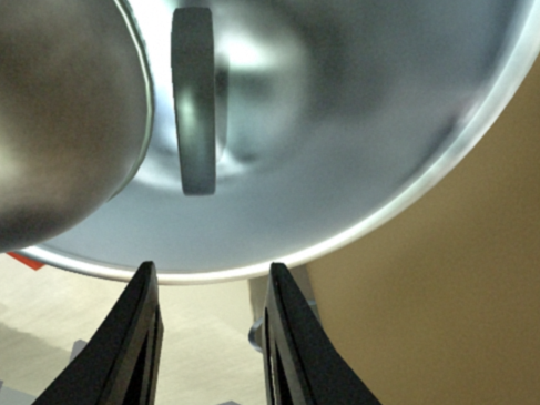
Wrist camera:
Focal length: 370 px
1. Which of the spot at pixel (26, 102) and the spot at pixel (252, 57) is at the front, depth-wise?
spot at pixel (26, 102)
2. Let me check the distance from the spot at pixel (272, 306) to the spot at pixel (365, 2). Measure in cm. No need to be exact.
15
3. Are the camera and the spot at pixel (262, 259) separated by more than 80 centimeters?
no
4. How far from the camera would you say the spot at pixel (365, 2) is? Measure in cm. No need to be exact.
17
